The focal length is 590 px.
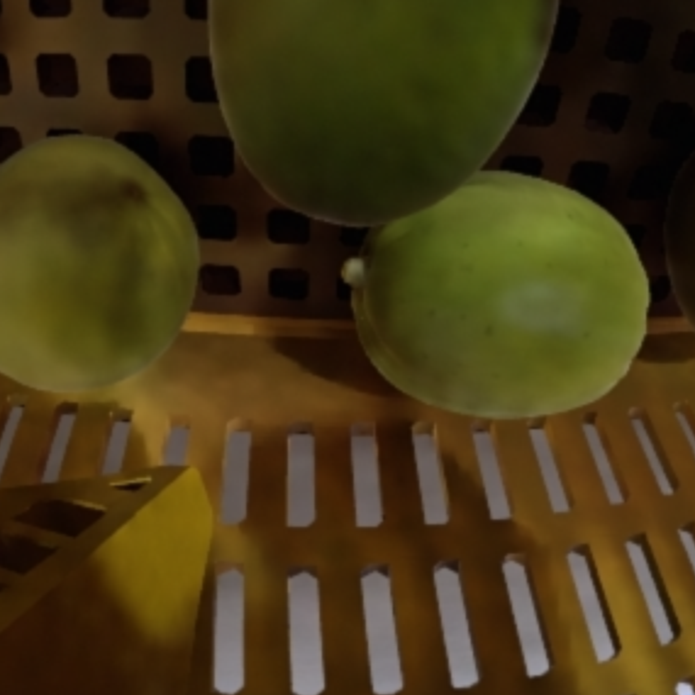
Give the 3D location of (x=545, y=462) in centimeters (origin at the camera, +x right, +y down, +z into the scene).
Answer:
(8.6, 5.5, 25.7)

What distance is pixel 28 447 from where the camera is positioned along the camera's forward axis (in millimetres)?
138

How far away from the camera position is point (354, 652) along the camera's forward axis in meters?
0.114

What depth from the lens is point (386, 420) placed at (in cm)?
15.5

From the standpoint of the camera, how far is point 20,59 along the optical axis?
11.2cm

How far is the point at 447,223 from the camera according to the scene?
0.356ft

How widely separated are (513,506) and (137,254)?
10.1cm

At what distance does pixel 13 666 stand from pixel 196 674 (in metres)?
0.069

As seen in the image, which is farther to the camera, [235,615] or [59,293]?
[235,615]

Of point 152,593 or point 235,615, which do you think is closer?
point 152,593

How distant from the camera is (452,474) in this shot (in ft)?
0.474

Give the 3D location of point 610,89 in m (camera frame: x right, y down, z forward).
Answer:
(0.061, -0.058, 0.118)

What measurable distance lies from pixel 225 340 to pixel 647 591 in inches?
18.72

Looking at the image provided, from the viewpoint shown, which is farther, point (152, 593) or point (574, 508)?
point (574, 508)

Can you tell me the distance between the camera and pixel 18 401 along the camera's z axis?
0.494 ft

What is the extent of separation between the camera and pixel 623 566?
0.412 ft

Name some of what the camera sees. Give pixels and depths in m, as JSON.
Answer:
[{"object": "green mango", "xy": [496, 337], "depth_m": 0.105}]

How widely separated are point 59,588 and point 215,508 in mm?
77
